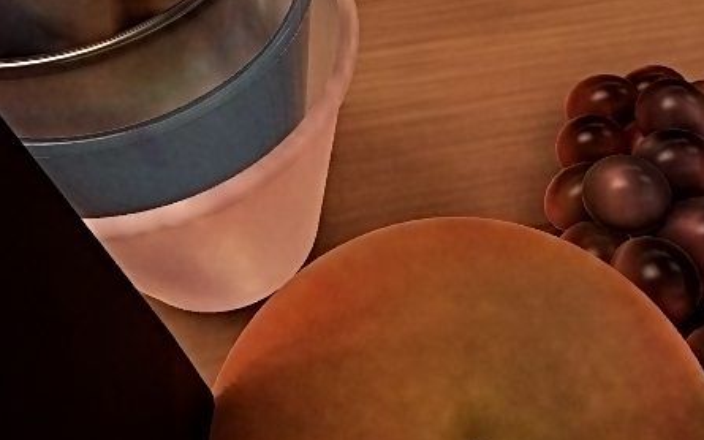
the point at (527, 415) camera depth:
7 centimeters
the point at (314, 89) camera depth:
17 centimeters
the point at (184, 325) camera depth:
19 centimeters
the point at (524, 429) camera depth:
7 centimeters
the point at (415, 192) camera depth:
20 centimeters
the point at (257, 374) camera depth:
8 centimeters
